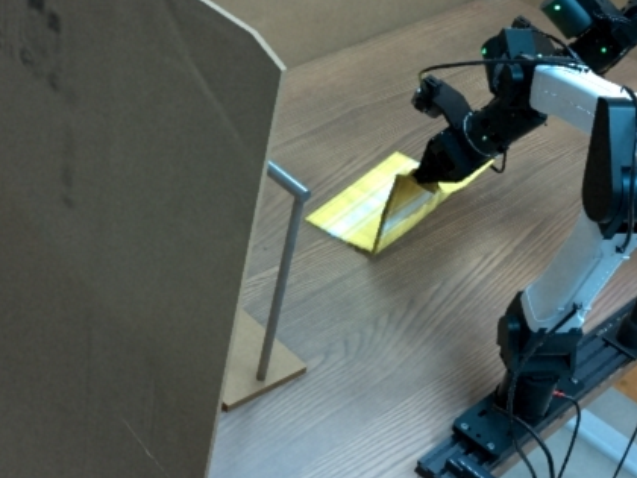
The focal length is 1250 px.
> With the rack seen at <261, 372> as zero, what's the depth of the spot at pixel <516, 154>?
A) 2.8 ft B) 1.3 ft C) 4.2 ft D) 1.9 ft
D) 1.9 ft
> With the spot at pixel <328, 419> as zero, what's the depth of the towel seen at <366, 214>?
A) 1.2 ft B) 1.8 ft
A) 1.2 ft
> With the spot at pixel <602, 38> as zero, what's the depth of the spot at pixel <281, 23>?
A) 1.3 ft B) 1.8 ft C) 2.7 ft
A) 1.3 ft
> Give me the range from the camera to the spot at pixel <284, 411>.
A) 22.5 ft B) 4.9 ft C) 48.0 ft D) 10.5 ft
B) 4.9 ft
